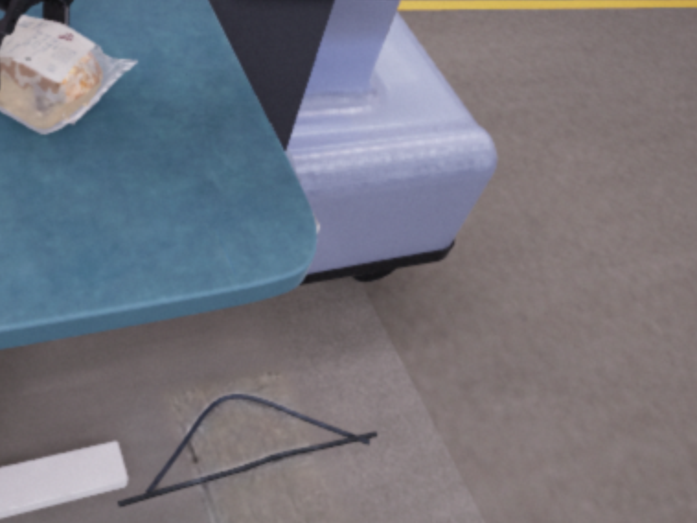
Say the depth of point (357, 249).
The camera is 1.44 meters from point (357, 249).
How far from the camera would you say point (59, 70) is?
Roughly 0.64 meters from the viewpoint.
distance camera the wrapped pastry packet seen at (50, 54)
Its depth is about 0.64 meters.
